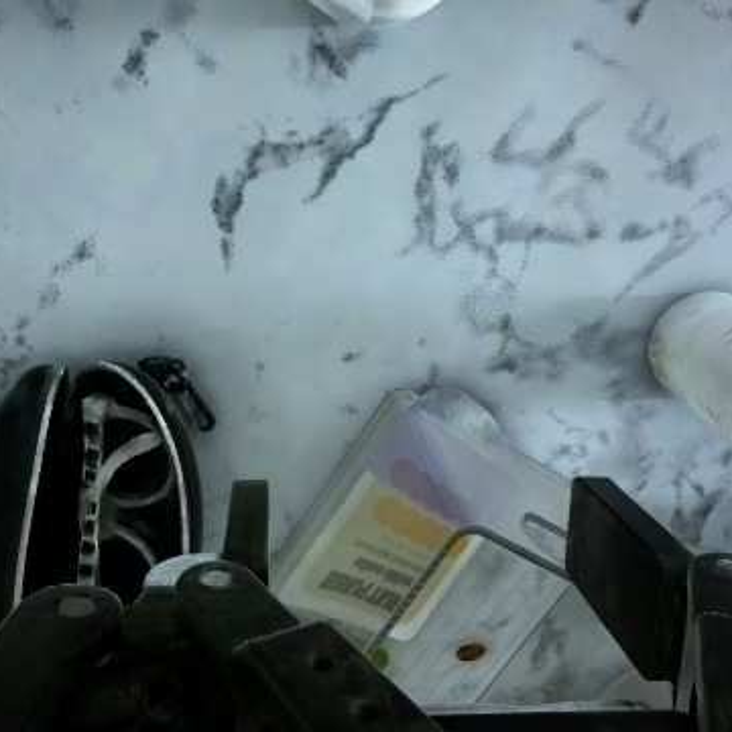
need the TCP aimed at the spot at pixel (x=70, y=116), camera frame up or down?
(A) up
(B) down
A

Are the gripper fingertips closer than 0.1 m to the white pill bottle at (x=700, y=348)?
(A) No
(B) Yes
A

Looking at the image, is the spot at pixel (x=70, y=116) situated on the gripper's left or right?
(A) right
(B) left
B

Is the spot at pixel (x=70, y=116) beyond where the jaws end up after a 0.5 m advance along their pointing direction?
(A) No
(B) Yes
A

